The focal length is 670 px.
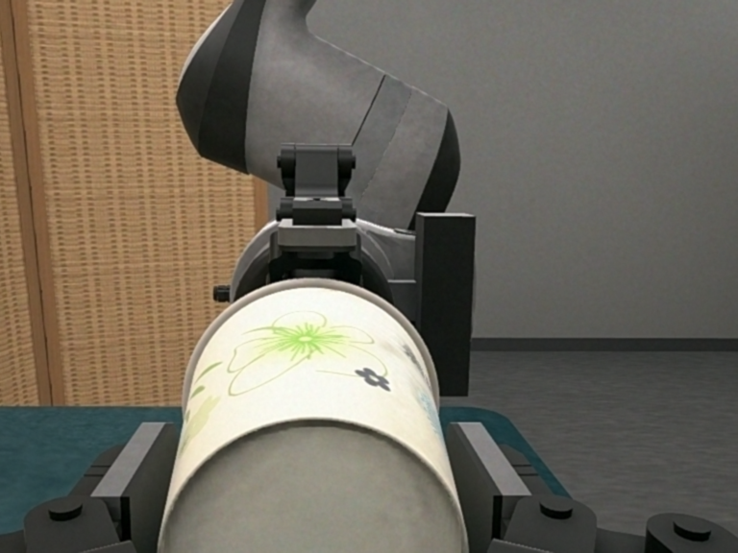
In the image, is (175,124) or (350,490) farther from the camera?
(175,124)

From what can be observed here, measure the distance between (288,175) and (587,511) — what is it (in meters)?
0.151

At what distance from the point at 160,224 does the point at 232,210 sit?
0.525 ft

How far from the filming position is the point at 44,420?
78.9cm

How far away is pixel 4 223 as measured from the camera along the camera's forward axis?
4.198 ft

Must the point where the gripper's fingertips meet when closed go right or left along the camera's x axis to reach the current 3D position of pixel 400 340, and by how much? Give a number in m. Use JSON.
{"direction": "right", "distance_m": 0.020}

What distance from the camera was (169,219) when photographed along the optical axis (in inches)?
56.95

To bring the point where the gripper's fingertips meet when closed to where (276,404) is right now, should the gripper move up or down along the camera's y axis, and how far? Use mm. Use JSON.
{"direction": "up", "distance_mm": 20}

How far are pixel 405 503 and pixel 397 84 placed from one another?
33.2cm

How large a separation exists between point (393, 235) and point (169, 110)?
1.194 meters

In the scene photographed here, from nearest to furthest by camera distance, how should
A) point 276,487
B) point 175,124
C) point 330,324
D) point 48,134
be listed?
1. point 276,487
2. point 330,324
3. point 48,134
4. point 175,124

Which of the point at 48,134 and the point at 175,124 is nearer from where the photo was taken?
the point at 48,134

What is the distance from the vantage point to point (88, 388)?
1.445 meters

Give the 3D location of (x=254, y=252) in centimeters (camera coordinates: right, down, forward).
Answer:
(-6.0, -1.3, 34.3)

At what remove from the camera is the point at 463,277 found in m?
0.328

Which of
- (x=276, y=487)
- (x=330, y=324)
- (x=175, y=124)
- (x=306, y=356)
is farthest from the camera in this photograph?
(x=175, y=124)

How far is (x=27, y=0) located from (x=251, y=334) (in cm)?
140.9

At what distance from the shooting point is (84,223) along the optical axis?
1.383 meters

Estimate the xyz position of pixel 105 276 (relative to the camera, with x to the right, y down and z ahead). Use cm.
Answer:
(-57.4, 0.1, 141.8)

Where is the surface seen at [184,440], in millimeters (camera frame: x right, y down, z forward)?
(-37, 32, 130)

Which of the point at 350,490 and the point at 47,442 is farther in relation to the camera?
the point at 47,442

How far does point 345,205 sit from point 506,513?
12.8 cm

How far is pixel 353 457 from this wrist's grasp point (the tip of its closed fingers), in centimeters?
3.8

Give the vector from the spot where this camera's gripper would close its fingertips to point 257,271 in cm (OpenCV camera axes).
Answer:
(-3.7, -4.5, 14.8)

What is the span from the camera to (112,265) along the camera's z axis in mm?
1419

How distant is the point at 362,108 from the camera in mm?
388

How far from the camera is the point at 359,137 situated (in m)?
0.389
